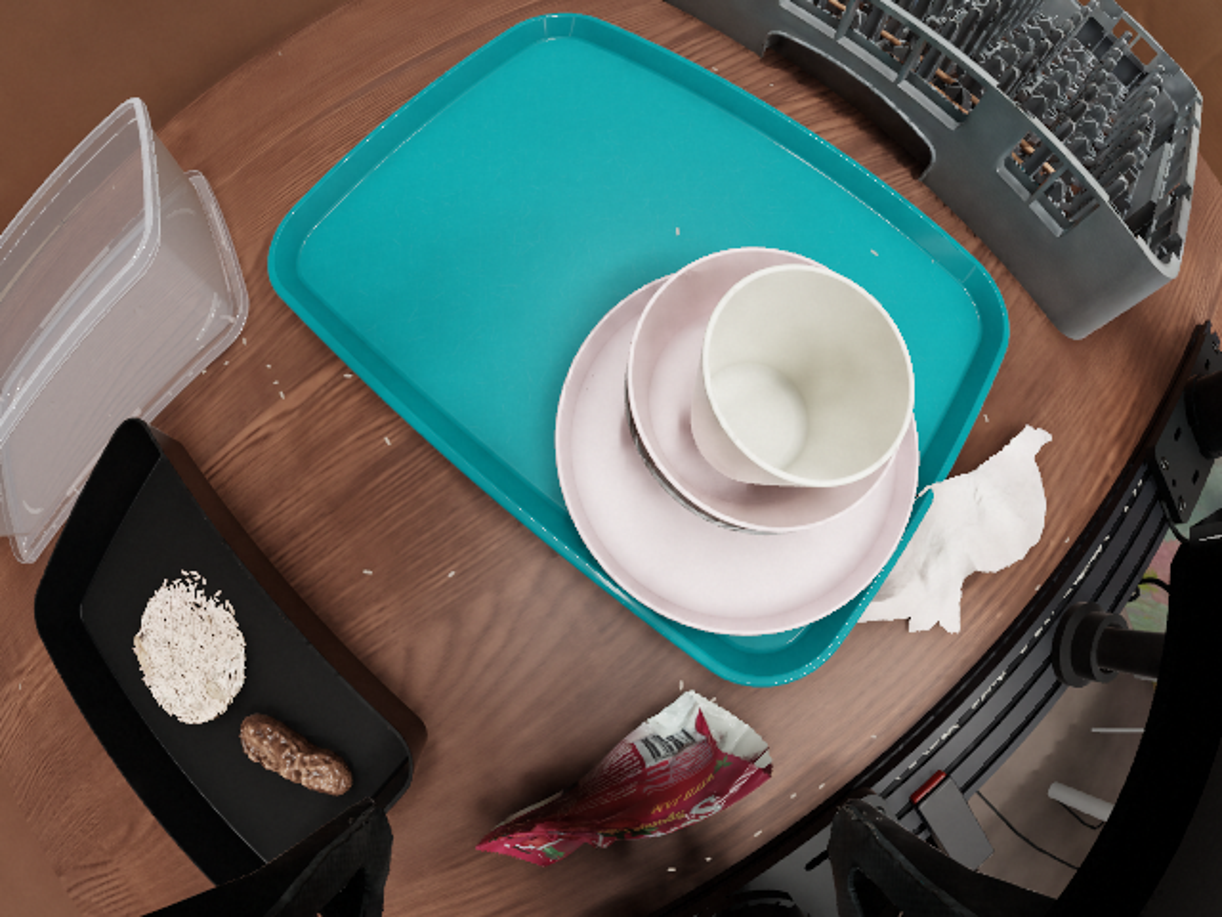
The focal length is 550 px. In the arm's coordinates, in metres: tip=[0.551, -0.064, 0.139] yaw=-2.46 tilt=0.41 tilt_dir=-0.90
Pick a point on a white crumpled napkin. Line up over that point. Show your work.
White crumpled napkin: at (991, 532)
Going straight down, the gripper lands at: (609, 667)
Offset right in the image ≈ 0.209 m
Offset up in the image ≈ 0.062 m
Image right, in the arm's axes = (cos(yaw), sin(yaw)) = (cos(-2.46), sin(-2.46)) = (-0.777, -0.630)
Image up, in the arm's axes = (-sin(yaw), cos(yaw)) = (0.630, -0.777)
Move = offset right · image right + offset up · image up = 0.209 · (-0.777, -0.630) + 0.062 · (0.630, -0.777) = (-0.123, -0.180) m
Goal = tip + move = (0.551, -0.064) + (-0.123, -0.180) = (0.428, -0.244) m
Length of the move = √((-0.123)² + (-0.180)²) = 0.218 m
Lined up to begin with (within 0.02 m)? 0.218 ≥ 0.02, so no
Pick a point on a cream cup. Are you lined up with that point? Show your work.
Cream cup: at (812, 413)
Going straight down, the gripper lands at: (609, 667)
Offset right in the image ≈ 0.093 m
Offset up in the image ≈ 0.121 m
Image right, in the arm's axes = (cos(yaw), sin(yaw)) = (cos(-2.46), sin(-2.46)) = (-0.777, -0.630)
Image up, in the arm's axes = (-sin(yaw), cos(yaw)) = (0.630, -0.777)
Move = offset right · image right + offset up · image up = 0.093 · (-0.777, -0.630) + 0.121 · (0.630, -0.777) = (0.004, -0.153) m
Goal = tip + move = (0.551, -0.064) + (0.004, -0.153) = (0.555, -0.217) m
Length of the move = √(0.004² + (-0.153)²) = 0.153 m
Lined up (within 0.02 m)? 0.153 ≥ 0.02, so no
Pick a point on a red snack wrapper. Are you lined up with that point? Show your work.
Red snack wrapper: at (676, 768)
Going straight down, the gripper lands at: (609, 667)
Offset right in the image ≈ 0.033 m
Offset up in the image ≈ -0.048 m
Image right, in the arm's axes = (cos(yaw), sin(yaw)) = (cos(-2.46), sin(-2.46)) = (-0.777, -0.630)
Image up, in the arm's axes = (-sin(yaw), cos(yaw)) = (0.630, -0.777)
Move = offset right · image right + offset up · image up = 0.033 · (-0.777, -0.630) + (-0.048) · (0.630, -0.777) = (-0.056, 0.017) m
Goal = tip + move = (0.551, -0.064) + (-0.056, 0.017) = (0.495, -0.047) m
Length of the move = √((-0.056)² + 0.017²) = 0.059 m
Lined up (within 0.02 m)? 0.059 ≥ 0.02, so no
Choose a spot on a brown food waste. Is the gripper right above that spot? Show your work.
Brown food waste: at (260, 746)
Going straight down, the gripper lands at: (609, 667)
Offset right in the image ≈ -0.194 m
Offset up in the image ≈ -0.060 m
Image right, in the arm's axes = (cos(yaw), sin(yaw)) = (cos(-2.46), sin(-2.46)) = (-0.777, -0.630)
Image up, in the arm's axes = (-sin(yaw), cos(yaw)) = (0.630, -0.777)
Move = offset right · image right + offset up · image up = -0.194 · (-0.777, -0.630) + (-0.060) · (0.630, -0.777) = (0.113, 0.169) m
Goal = tip + move = (0.551, -0.064) + (0.113, 0.169) = (0.664, 0.105) m
Length of the move = √(0.113² + 0.169²) = 0.203 m
Lined up (within 0.02 m)? 0.203 ≥ 0.02, so no
